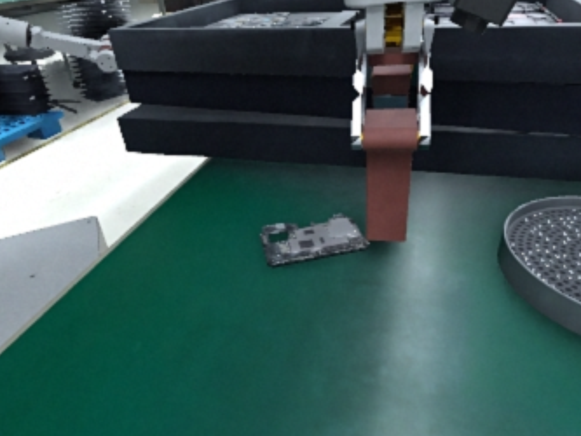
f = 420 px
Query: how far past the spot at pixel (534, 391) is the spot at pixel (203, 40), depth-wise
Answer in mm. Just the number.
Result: 184
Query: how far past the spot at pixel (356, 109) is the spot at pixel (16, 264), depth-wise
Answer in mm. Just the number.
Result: 691
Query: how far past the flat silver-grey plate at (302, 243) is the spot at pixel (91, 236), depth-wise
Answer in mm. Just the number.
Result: 660
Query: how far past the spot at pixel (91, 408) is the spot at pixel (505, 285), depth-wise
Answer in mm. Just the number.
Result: 52
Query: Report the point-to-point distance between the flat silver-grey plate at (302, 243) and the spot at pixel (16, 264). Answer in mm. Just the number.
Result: 832
